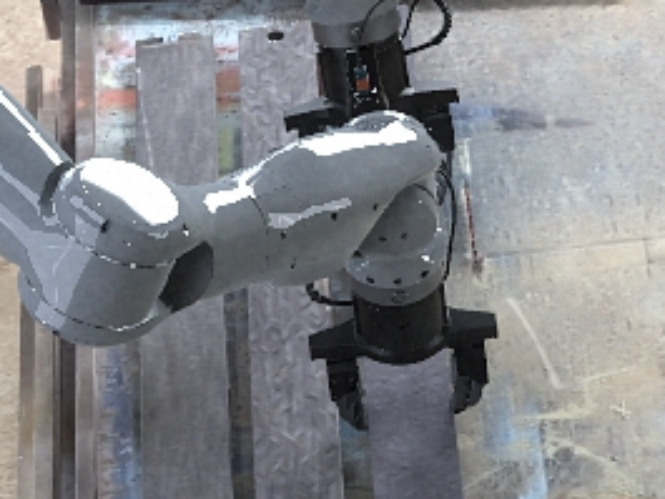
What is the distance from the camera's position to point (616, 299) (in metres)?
3.940

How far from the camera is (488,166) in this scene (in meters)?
4.128

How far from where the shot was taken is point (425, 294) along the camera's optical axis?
3.658 m

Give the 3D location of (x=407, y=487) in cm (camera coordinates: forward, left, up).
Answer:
(370.8, -5.9, -18.8)

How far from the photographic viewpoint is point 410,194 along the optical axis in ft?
11.695

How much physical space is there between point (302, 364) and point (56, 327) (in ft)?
1.743

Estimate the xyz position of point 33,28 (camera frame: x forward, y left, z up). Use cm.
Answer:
(578.4, 36.7, 27.2)

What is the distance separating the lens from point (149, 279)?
11.005 feet

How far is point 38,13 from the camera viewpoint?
5813 millimetres

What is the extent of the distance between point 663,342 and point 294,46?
22.56 inches

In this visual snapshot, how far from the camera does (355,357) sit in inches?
146.69

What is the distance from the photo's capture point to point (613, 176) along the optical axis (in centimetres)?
409.6

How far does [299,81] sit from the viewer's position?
4.238 metres

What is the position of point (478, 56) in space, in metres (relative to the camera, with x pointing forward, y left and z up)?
(4.283, -0.132, 0.176)
